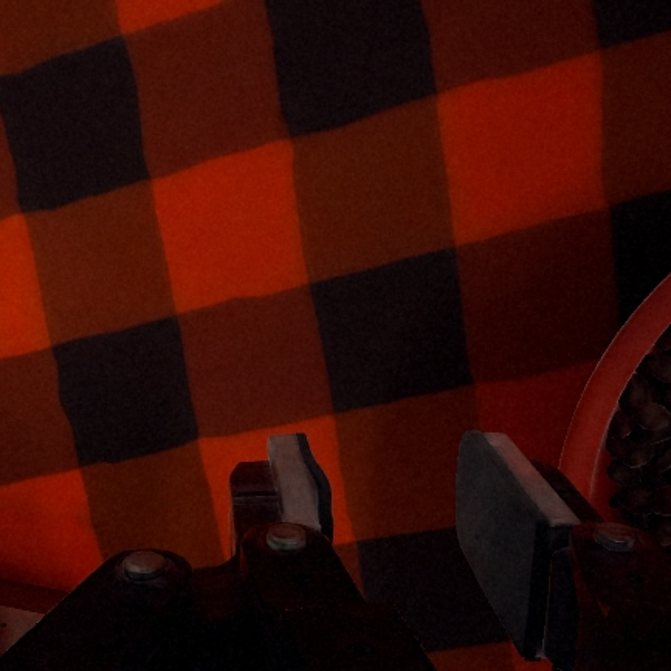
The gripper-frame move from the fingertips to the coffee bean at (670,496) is 3 in to the right, 1 in down and 2 in forward.
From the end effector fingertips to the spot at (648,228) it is 5 in.
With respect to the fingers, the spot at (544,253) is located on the right.
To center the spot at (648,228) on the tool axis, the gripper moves 3 in to the right and 1 in up.
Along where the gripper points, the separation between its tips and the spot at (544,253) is 4 in.
